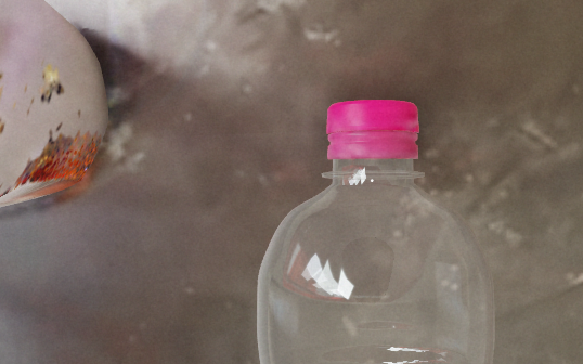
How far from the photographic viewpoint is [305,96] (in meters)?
0.179

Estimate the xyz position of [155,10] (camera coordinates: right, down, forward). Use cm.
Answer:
(-5.0, -6.4, 18.1)

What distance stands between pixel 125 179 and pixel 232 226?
0.044 m

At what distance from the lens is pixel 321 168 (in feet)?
0.593

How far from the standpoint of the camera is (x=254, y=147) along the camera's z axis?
7.20 inches

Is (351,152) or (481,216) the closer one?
(351,152)

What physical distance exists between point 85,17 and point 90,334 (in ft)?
0.396

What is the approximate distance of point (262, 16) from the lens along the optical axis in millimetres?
177

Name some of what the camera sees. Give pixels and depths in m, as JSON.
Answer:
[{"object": "oil bottle", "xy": [344, 340], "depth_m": 0.116}]

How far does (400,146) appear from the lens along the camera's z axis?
0.135 metres

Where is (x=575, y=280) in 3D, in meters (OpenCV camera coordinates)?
(0.109, 0.038, 0.175)

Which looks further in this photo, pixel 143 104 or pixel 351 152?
pixel 143 104

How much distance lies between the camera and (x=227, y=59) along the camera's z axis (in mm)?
180

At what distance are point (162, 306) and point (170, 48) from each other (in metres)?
0.098

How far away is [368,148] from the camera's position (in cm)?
13.4

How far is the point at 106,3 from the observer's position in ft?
0.600

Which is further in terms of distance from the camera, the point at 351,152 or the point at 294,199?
the point at 294,199

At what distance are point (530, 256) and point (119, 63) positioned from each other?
17.1 cm
